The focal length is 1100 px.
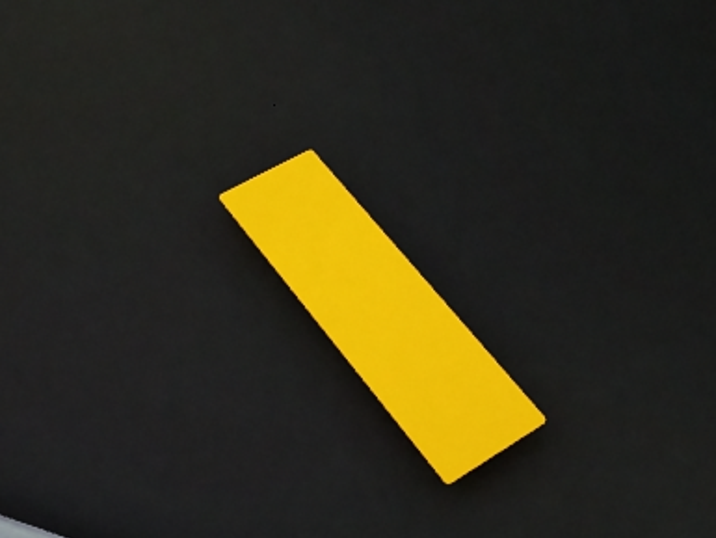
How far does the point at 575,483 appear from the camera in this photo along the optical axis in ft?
0.43

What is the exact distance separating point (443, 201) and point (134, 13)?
0.193ft

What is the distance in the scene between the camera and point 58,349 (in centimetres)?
13.9

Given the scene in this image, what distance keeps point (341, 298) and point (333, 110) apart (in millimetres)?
36

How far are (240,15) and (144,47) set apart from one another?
16 millimetres

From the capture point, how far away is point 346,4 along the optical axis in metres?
0.18

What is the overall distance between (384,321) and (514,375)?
18 mm

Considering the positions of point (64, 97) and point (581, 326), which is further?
point (64, 97)

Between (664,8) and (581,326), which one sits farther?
(664,8)

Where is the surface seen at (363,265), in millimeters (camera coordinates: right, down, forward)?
(1, 0, 143)

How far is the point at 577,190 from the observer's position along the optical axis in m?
0.16

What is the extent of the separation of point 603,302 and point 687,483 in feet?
0.09

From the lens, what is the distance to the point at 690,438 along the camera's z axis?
0.13m

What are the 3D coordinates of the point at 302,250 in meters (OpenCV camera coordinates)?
(-0.007, -0.002, 0.144)

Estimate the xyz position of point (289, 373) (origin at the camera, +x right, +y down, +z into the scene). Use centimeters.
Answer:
(-0.9, 1.3, 13.8)

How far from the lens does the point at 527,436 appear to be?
13.4 cm

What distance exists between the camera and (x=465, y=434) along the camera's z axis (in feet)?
0.42

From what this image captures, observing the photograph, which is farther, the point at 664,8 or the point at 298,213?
the point at 664,8

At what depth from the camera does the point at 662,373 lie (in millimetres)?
140

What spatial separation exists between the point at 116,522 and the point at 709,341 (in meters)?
0.08

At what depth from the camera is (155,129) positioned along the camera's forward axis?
0.528 ft
